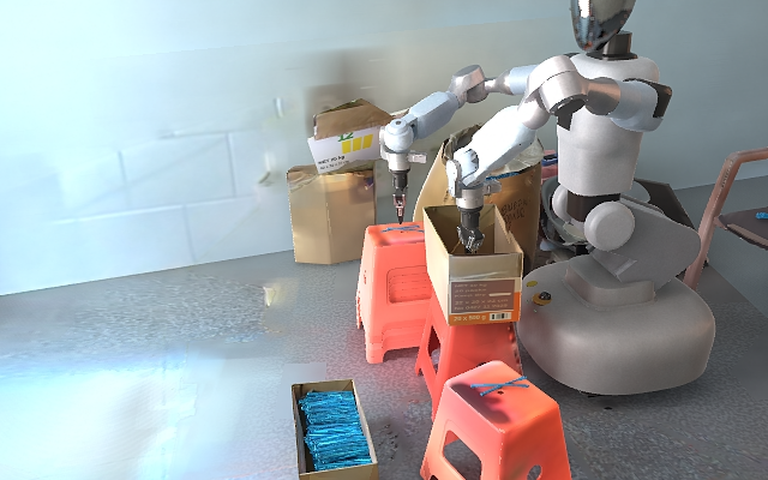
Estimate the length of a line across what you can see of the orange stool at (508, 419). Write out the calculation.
Real size: about 31.8 cm
Edge pixels: (434, 419), (561, 419)
Apparent size = 561 - 434 = 127 px
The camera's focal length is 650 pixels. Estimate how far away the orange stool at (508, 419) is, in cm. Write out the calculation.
Distance = focal length * real size / apparent size = 650 * 31.8 / 127 = 162.8 cm
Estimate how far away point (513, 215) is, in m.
2.40
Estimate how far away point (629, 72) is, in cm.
167.6
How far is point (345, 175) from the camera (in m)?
2.79
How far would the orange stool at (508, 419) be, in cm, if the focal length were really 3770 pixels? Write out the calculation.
Distance = focal length * real size / apparent size = 3770 * 31.8 / 127 = 944.0 cm
